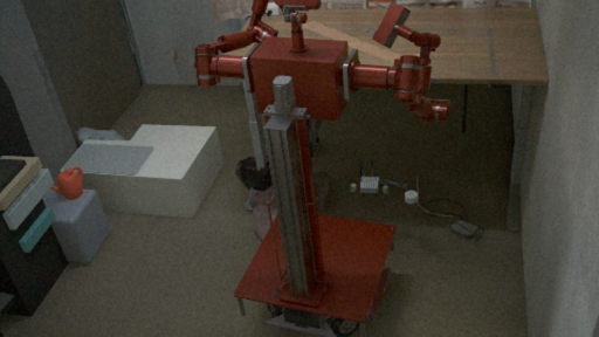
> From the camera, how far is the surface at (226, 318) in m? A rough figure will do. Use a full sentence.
From the viewpoint of this photo, the surface at (226, 318) is 2.8 metres away.
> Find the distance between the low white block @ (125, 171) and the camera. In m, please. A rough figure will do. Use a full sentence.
In this image, the depth of the low white block @ (125, 171) is roughly 3.4 metres.
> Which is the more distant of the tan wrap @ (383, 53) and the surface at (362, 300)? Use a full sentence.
From the camera's viewpoint, the farther of the tan wrap @ (383, 53) and the surface at (362, 300) is the tan wrap @ (383, 53).
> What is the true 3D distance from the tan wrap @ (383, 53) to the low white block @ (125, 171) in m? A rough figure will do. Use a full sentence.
The estimated distance from the low white block @ (125, 171) to the tan wrap @ (383, 53) is 1.5 metres.
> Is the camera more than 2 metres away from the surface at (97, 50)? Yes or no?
yes
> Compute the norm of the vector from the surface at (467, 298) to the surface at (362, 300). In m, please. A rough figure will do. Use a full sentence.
As the crow flies, the surface at (467, 298) to the surface at (362, 300) is 0.6 metres.
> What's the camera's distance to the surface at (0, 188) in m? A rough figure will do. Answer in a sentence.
The distance from the camera to the surface at (0, 188) comes out to 2.7 metres.
